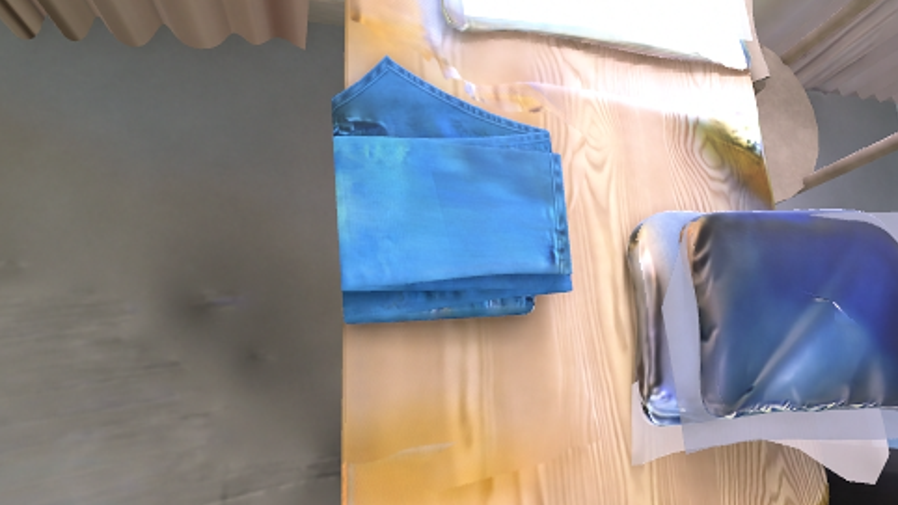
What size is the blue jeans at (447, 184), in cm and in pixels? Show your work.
Real span ≈ 23.7 cm
Edges: (335, 191), (562, 178)
Span in the image = √((562 - 335)² + (191 - 178)²) = 227 px
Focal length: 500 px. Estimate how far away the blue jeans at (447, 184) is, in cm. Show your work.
Depth = focal length × real span / span in the image = 500 × 23.7 / 227 = 52.2 cm
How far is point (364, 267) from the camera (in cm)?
47.3
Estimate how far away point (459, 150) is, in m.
0.52
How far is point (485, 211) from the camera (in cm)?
51.5
